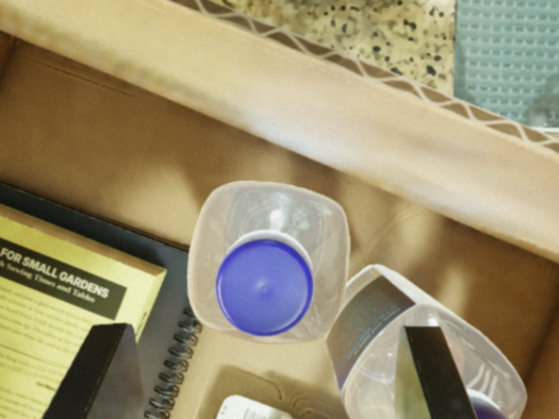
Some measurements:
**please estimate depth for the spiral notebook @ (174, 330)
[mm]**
322 millimetres

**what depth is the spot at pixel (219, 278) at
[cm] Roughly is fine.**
15 centimetres

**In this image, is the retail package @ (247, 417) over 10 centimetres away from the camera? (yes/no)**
yes

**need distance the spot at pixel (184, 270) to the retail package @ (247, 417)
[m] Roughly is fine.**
0.10 metres

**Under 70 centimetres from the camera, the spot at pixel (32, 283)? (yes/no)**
yes

